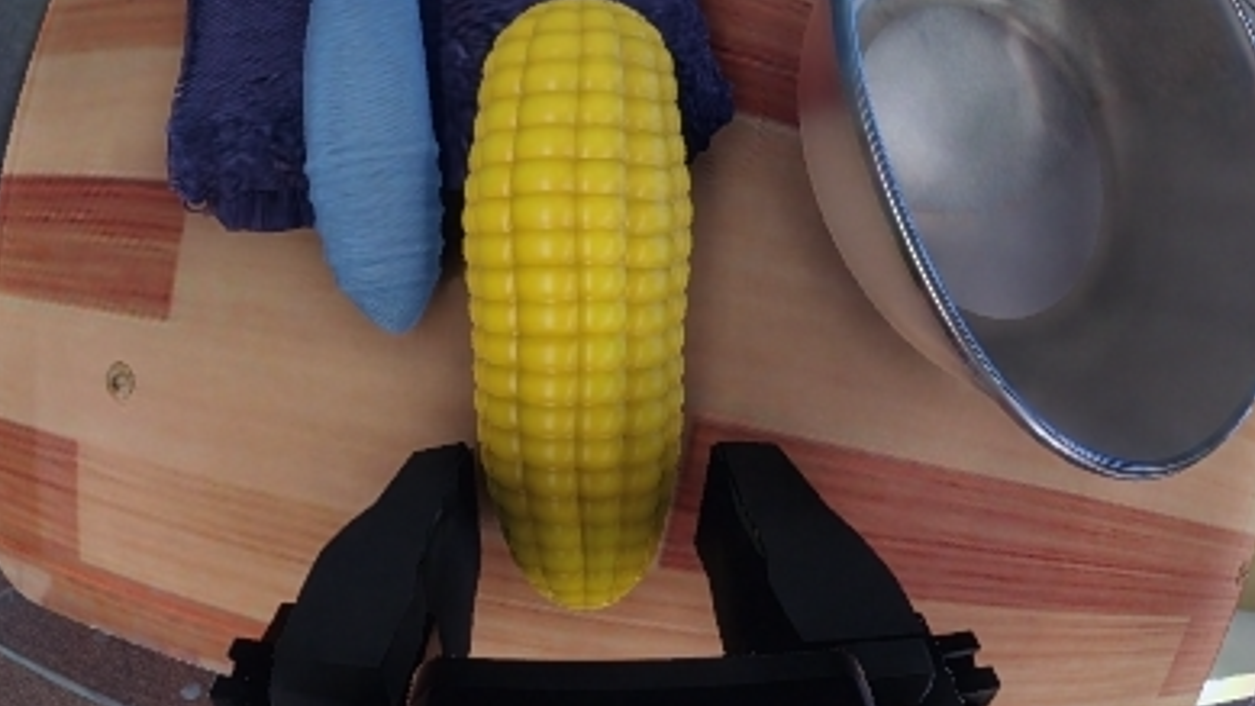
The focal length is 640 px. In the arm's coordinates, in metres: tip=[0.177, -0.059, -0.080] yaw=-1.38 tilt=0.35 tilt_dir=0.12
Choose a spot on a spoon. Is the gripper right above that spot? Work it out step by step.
Spoon: pixel (375, 66)
Spot straight below the gripper: (600, 496)
Error right in the picture: about -0.036 m
Error up in the picture: about 0.073 m
Picture right, in the arm's axes = (cos(yaw), sin(yaw)) = (cos(-1.38), sin(-1.38)) = (0.190, -0.982)
Picture up, in the arm's axes = (-sin(yaw), cos(yaw)) = (0.982, 0.190)
Move = error right * picture right + error up * picture up = -0.036 * (0.190, -0.982) + 0.073 * (0.982, 0.190) = (0.065, 0.049) m
New position = tip + move = (0.177, -0.059) + (0.065, 0.049) = (0.242, -0.010) m
Distance to move = sqrt(0.065^2 + 0.049^2) = 0.081 m
Lined up (within 0.02 m)? 0.081 >= 0.02, so no
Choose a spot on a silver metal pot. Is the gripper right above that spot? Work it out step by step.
Silver metal pot: pixel (946, 85)
Spot straight below the gripper: (600, 496)
Error right in the picture: about 0.072 m
Error up in the picture: about 0.085 m
Picture right, in the arm's axes = (cos(yaw), sin(yaw)) = (cos(-1.38), sin(-1.38)) = (0.190, -0.982)
Picture up, in the arm's axes = (-sin(yaw), cos(yaw)) = (0.982, 0.190)
Move = error right * picture right + error up * picture up = 0.072 * (0.190, -0.982) + 0.085 * (0.982, 0.190) = (0.097, -0.055) m
New position = tip + move = (0.177, -0.059) + (0.097, -0.055) = (0.274, -0.114) m
Distance to move = sqrt(0.097^2 + (-0.055)^2) = 0.112 m
Lined up (within 0.02 m)? 0.112 >= 0.02, so no
